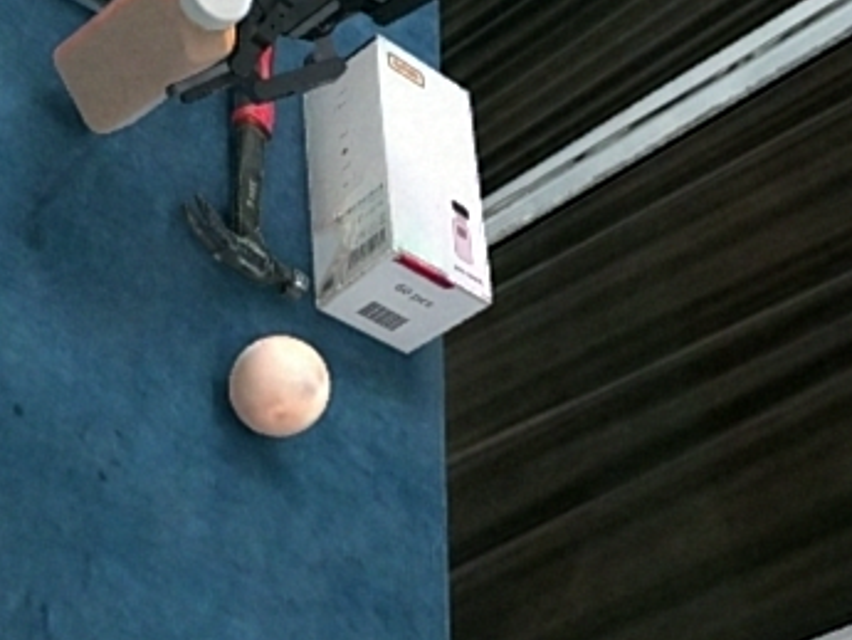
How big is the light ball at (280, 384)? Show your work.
True span ≈ 6.1 cm
Endpoints: (244, 421), (314, 351)
Apparent span = √((314 − 244)² + (421 − 351)²) = 99 px
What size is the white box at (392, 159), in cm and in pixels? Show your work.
True span ≈ 23.8 cm
Endpoints: (383, 37), (407, 352)
Apparent span = √((407 − 383)² + (352 − 37)²) = 316 px
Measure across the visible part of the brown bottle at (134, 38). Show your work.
True span ≈ 5.9 cm
Endpoints: (110, 5), (167, 85)
Apparent span = √((167 − 110)² + (85 − 5)²) = 98 px
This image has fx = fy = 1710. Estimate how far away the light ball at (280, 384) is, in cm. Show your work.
Distance from the camera = focal length × true span / apparent span = 1710 × 6.1 / 99 = 105.4 cm
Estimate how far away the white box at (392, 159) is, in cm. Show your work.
Distance from the camera = focal length × true span / apparent span = 1710 × 23.8 / 316 = 128.8 cm
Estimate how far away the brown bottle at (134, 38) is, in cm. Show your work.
Distance from the camera = focal length × true span / apparent span = 1710 × 5.9 / 98 = 102.9 cm
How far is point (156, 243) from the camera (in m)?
1.106
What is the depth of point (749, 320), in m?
1.285
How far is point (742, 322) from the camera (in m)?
1.288
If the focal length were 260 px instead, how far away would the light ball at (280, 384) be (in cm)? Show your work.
Distance from the camera = focal length × true span / apparent span = 260 × 6.1 / 99 = 16.0 cm
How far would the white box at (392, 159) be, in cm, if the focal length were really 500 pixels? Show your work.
Distance from the camera = focal length × true span / apparent span = 500 × 23.8 / 316 = 37.7 cm
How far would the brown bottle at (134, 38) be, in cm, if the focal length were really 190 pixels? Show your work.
Distance from the camera = focal length × true span / apparent span = 190 × 5.9 / 98 = 11.4 cm
